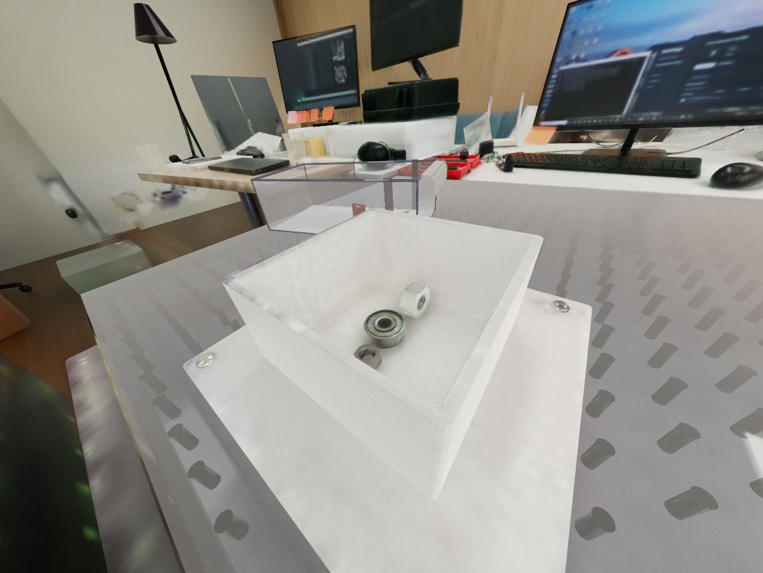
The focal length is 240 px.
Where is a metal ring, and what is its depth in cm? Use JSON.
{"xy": [384, 316], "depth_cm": 14.0}
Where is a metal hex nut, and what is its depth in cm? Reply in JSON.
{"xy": [413, 295], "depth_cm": 13.8}
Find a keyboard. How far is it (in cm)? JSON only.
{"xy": [532, 159], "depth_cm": 77.1}
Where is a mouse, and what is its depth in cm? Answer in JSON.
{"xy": [740, 175], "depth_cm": 45.2}
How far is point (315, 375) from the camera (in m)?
0.088
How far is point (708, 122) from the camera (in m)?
0.612
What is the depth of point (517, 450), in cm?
8.9
